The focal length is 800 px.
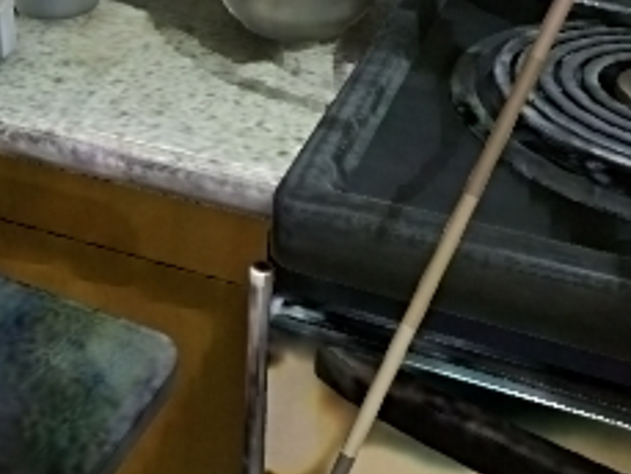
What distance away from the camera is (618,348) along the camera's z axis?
0.344 metres

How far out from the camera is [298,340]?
0.384 meters

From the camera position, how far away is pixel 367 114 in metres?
0.428

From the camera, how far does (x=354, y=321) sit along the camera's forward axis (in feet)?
1.257

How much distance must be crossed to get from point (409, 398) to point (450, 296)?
0.048 metres

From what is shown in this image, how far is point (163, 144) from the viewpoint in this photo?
494 millimetres

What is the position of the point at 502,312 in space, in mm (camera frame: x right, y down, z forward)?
(77, 31, 351)

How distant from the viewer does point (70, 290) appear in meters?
0.634

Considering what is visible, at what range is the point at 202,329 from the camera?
61.0 centimetres

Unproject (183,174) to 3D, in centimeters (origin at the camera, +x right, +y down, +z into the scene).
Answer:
(-8.1, -3.8, 48.3)

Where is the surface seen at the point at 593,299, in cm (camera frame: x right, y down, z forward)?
(10.7, 2.4, 33.4)

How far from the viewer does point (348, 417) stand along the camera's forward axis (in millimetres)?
404

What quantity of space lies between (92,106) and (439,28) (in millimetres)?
237

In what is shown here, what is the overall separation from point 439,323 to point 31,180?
1.120 ft

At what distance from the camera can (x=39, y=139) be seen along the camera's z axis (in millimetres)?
503
